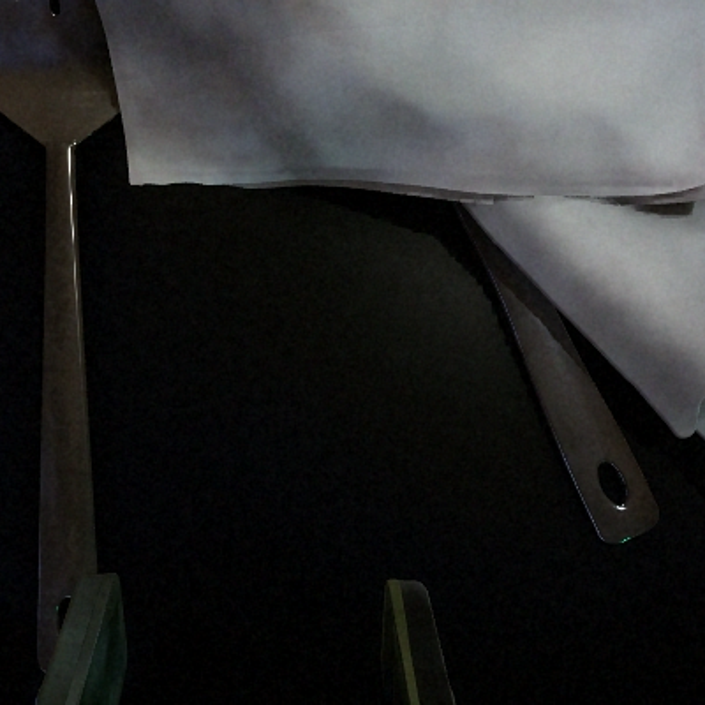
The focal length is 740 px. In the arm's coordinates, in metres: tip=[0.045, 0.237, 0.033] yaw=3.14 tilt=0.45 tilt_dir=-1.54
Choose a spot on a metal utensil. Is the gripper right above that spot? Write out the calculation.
Metal utensil: at (577, 430)
Where the gripper would land: (271, 510)
Gap right in the picture ≈ 0.088 m
Gap up in the picture ≈ 0.024 m
Picture right, in the arm's axes = (cos(yaw), sin(yaw)) = (cos(3.14), sin(3.14)) = (-1.000, 0.002)
Picture up, in the arm's axes = (-sin(yaw), cos(yaw)) = (-0.002, -1.000)
Move = gap right × picture right + gap up × picture up = 0.088 × (-1.000, 0.002) + 0.024 × (-0.002, -1.000) = (-0.088, -0.024) m
Target = tip + move = (0.045, 0.237) + (-0.088, -0.024) = (-0.043, 0.213) m
Length of the move = √((-0.088)² + (-0.024)²) = 0.091 m
Lined up (within 0.02 m)? 0.091 ≥ 0.02, so no
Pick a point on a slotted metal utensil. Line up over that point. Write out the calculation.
Slotted metal utensil: at (36, 64)
Where the gripper would land: (271, 510)
Gap right in the picture ≈ -0.070 m
Gap up in the picture ≈ 0.132 m
Picture right, in the arm's axes = (cos(yaw), sin(yaw)) = (cos(3.14), sin(3.14)) = (-1.000, 0.002)
Picture up, in the arm's axes = (-sin(yaw), cos(yaw)) = (-0.002, -1.000)
Move = gap right × picture right + gap up × picture up = -0.070 × (-1.000, 0.002) + 0.132 × (-0.002, -1.000) = (0.070, -0.132) m
Target = tip + move = (0.045, 0.237) + (0.070, -0.132) = (0.115, 0.105) m
Length of the move = √(0.070² + (-0.132)²) = 0.149 m
Lined up to begin with (within 0.02 m)? 0.149 ≥ 0.02, so no
